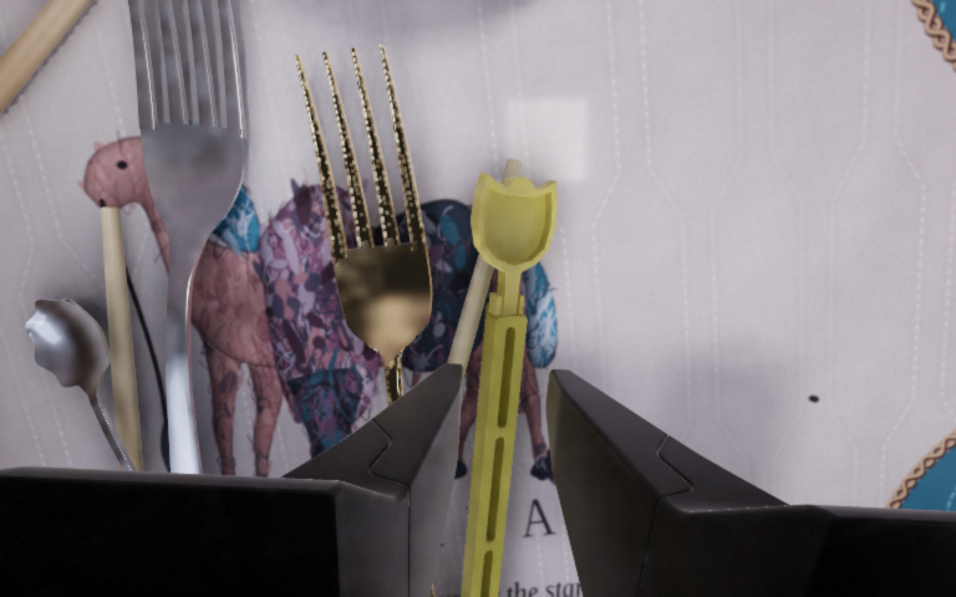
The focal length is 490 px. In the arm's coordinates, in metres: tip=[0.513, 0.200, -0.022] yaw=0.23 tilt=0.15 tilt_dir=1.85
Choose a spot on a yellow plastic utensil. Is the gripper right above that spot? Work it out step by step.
Yellow plastic utensil: pixel (518, 214)
Going straight down, the gripper lands at: (500, 362)
Error right in the image ~ 0.003 m
Error up in the image ~ 0.038 m
Image right, in the arm's axes = (cos(yaw), sin(yaw)) = (cos(0.23), sin(0.23)) = (0.974, 0.228)
Image up, in the arm's axes = (-sin(yaw), cos(yaw)) = (-0.228, 0.974)
Move = error right * image right + error up * image up = 0.003 * (0.974, 0.228) + 0.038 * (-0.228, 0.974) = (-0.006, 0.038) m
Goal = tip + move = (0.513, 0.200) + (-0.006, 0.038) = (0.507, 0.238) m
Distance to move = sqrt((-0.006)**2 + 0.038**2) = 0.038 m
Lined up (within 0.02 m)? 0.038 >= 0.02, so no
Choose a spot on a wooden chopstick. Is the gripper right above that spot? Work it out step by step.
Wooden chopstick: pixel (110, 234)
Going straight down, the gripper lands at: (500, 362)
Error right in the image ~ -0.105 m
Error up in the image ~ 0.027 m
Image right, in the arm's axes = (cos(yaw), sin(yaw)) = (cos(0.23), sin(0.23)) = (0.974, 0.228)
Image up, in the arm's axes = (-sin(yaw), cos(yaw)) = (-0.228, 0.974)
Move = error right * image right + error up * image up = -0.105 * (0.974, 0.228) + 0.027 * (-0.228, 0.974) = (-0.108, 0.002) m
Goal = tip + move = (0.513, 0.200) + (-0.108, 0.002) = (0.405, 0.202) m
Distance to move = sqrt((-0.108)**2 + 0.002**2) = 0.108 m
Lined up (within 0.02 m)? 0.108 >= 0.02, so no
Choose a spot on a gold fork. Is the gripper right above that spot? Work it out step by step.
Gold fork: pixel (387, 322)
Going straight down, the gripper lands at: (500, 362)
Error right in the image ~ -0.030 m
Error up in the image ~ 0.007 m
Image right, in the arm's axes = (cos(yaw), sin(yaw)) = (cos(0.23), sin(0.23)) = (0.974, 0.228)
Image up, in the arm's axes = (-sin(yaw), cos(yaw)) = (-0.228, 0.974)
Move = error right * image right + error up * image up = -0.030 * (0.974, 0.228) + 0.007 * (-0.228, 0.974) = (-0.031, 0.000) m
Goal = tip + move = (0.513, 0.200) + (-0.031, 0.000) = (0.482, 0.200) m
Distance to move = sqrt((-0.031)**2 + 0.000**2) = 0.031 m
Lined up (within 0.02 m)? 0.031 >= 0.02, so no
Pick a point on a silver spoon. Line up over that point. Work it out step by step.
Silver spoon: pixel (62, 353)
Going straight down, the gripper lands at: (500, 362)
Error right in the image ~ -0.122 m
Error up in the image ~ -0.007 m
Image right, in the arm's axes = (cos(yaw), sin(yaw)) = (cos(0.23), sin(0.23)) = (0.974, 0.228)
Image up, in the arm's axes = (-sin(yaw), cos(yaw)) = (-0.228, 0.974)
Move = error right * image right + error up * image up = -0.122 * (0.974, 0.228) + (-0.007) * (-0.228, 0.974) = (-0.117, -0.035) m
Goal = tip + move = (0.513, 0.200) + (-0.117, -0.035) = (0.396, 0.165) m
Distance to move = sqrt((-0.117)**2 + (-0.035)**2) = 0.122 m
Lined up before moving (within 0.02 m)? 0.122 >= 0.02, so no
